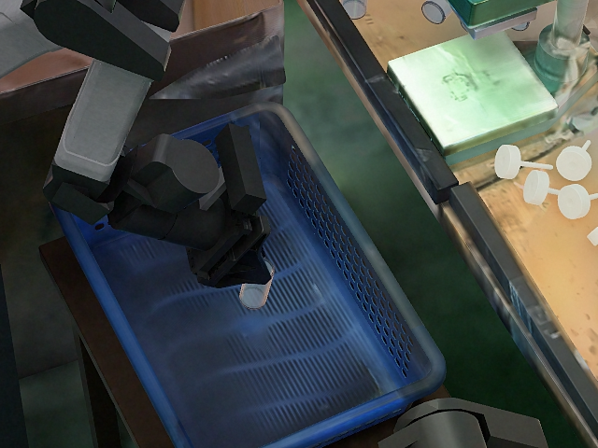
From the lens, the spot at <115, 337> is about 2.04 m away.
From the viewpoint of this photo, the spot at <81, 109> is 1.75 m away.
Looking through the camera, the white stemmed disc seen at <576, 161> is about 1.90 m away.
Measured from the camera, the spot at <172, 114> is 2.19 m away.
